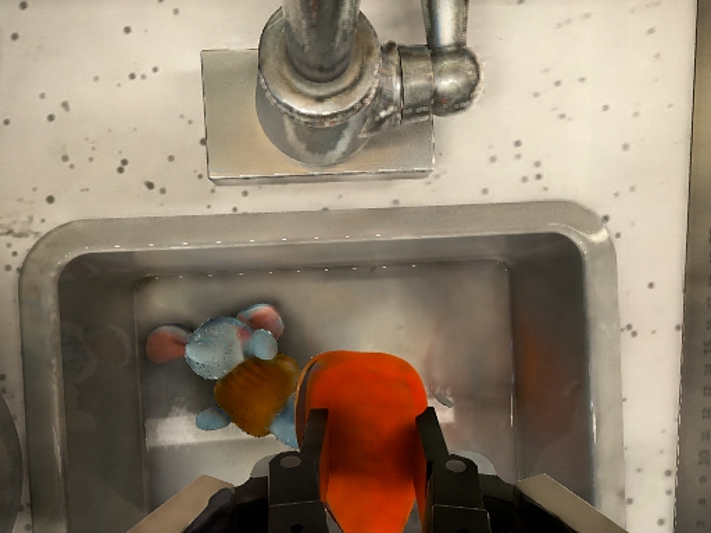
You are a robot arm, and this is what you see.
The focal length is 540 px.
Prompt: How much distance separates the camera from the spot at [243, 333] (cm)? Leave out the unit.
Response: 26.7

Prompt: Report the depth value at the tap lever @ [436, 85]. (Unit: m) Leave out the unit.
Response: 0.179

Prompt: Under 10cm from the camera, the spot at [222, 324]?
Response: No

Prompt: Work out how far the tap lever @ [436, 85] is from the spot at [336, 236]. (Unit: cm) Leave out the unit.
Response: 7.6

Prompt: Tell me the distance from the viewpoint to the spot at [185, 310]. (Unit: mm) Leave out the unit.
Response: 289

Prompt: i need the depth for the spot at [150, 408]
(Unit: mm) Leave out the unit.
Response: 288

